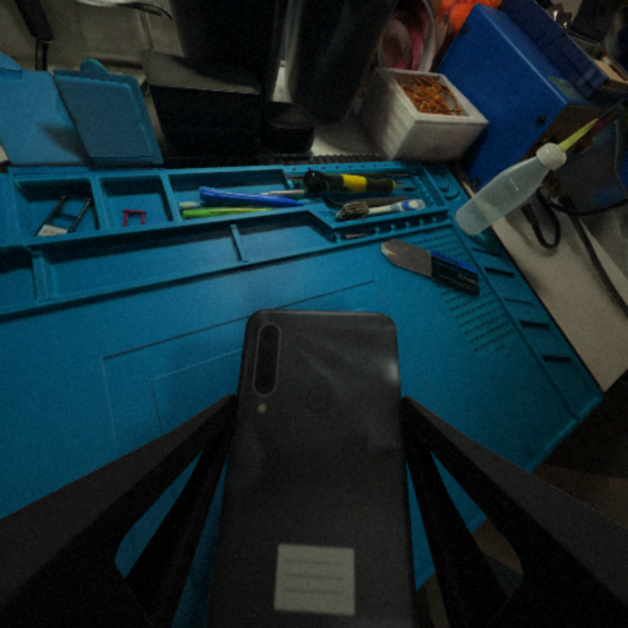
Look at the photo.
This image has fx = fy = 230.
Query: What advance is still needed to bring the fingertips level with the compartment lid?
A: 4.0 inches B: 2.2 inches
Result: A
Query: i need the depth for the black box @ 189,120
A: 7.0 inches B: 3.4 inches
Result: A
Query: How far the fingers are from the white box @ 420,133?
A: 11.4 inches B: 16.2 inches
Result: A
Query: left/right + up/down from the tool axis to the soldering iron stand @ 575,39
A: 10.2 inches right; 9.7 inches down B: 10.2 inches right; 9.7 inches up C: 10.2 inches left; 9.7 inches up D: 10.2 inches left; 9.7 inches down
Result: B
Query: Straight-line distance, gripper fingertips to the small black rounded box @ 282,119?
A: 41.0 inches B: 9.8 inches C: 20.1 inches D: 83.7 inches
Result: B
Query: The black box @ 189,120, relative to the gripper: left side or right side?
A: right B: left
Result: B
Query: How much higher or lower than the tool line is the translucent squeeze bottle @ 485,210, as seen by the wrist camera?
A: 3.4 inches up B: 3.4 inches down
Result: A
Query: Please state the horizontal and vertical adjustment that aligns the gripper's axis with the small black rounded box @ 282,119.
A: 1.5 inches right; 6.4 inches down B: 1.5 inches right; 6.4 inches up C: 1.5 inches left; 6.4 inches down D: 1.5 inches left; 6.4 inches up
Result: D
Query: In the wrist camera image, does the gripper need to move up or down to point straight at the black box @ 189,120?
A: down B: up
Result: B
